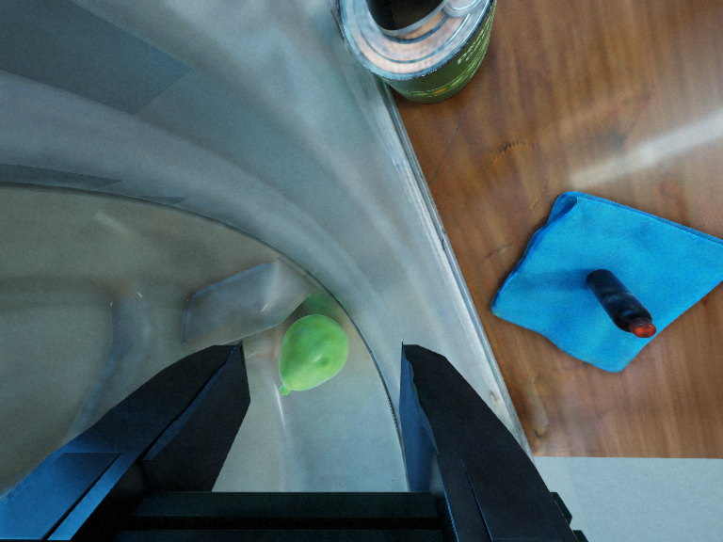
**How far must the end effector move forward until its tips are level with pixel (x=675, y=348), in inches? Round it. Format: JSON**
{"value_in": 4}

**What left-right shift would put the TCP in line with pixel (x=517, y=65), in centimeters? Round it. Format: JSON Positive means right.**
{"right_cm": 11}

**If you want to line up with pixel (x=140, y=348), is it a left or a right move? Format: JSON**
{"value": "left"}

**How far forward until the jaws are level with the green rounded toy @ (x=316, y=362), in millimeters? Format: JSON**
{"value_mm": 36}

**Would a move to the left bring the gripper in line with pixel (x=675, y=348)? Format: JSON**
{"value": false}

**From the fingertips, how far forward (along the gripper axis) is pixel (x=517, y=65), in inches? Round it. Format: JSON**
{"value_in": 5}

